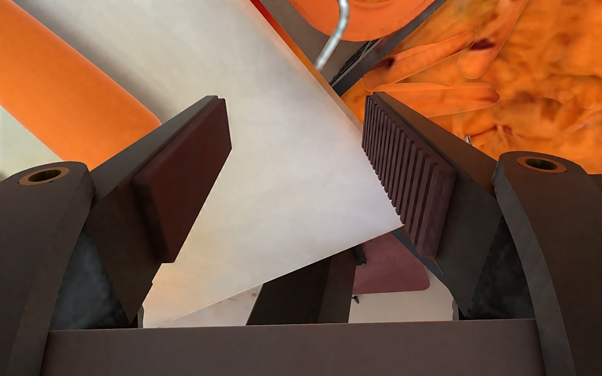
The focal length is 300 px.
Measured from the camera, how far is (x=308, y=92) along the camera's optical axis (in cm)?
16.2

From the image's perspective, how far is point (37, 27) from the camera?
15.4 cm

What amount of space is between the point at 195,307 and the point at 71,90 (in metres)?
0.28

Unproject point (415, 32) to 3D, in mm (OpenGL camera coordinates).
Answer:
(131, 177, -341)

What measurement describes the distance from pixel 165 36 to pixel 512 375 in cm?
18.8

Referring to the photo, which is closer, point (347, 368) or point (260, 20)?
point (347, 368)

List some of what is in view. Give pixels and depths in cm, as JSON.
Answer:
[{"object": "carrot", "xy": [419, 61], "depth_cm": 33.2}]

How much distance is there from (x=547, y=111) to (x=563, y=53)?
2.10 inches

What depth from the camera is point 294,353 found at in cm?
2.5

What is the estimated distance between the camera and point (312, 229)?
22.9 cm

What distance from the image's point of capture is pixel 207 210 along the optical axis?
0.24m

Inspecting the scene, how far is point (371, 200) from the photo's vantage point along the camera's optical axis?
20.0 cm

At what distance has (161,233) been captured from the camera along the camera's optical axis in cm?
6.2

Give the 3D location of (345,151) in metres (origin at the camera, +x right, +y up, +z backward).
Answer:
(0.027, 0.022, -0.180)

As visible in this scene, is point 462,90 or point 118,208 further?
point 462,90

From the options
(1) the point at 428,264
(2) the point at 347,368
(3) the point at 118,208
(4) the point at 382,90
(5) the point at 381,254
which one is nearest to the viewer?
(2) the point at 347,368

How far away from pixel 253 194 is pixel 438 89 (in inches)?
9.70

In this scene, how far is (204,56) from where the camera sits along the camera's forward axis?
0.16 m
